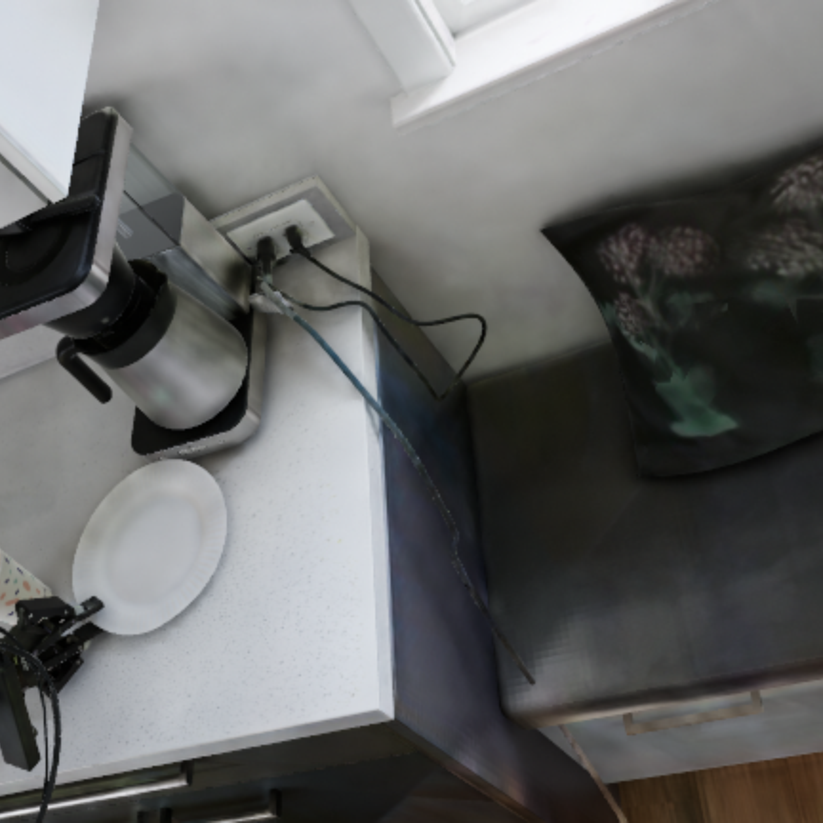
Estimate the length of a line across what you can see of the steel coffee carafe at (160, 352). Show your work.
True size ≈ 14.4 cm
Edge pixels: (124, 394), (203, 303)
Apparent size = √((203 - 124)² + (394 - 303)²) = 121 px
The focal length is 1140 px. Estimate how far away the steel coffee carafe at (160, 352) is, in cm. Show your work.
Distance from the camera = focal length · true size / apparent size = 1140 · 14.4 / 121 = 135.7 cm
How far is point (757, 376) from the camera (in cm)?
136.3
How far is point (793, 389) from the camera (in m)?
1.359
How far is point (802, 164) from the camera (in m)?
1.337
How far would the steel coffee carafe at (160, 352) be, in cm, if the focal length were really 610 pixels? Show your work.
Distance from the camera = focal length · true size / apparent size = 610 · 14.4 / 121 = 72.6 cm
